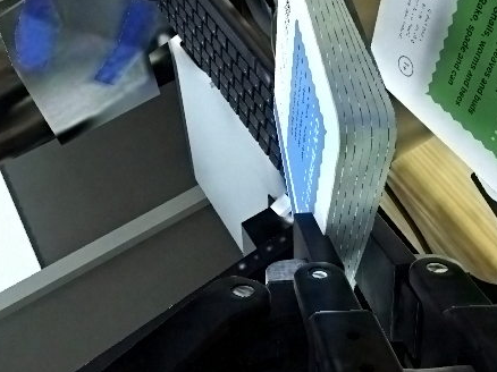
- point (244, 61) along-axis offset from the jaw tips: 0.336 m.
- point (451, 62) alignment move from the gripper's centerline: Right: 0.053 m and up: 0.049 m.
- point (244, 61) in-plane TCP correction: Left: 0.016 m and up: 0.017 m.
- end effector approach offset of point (451, 62): 0.057 m.
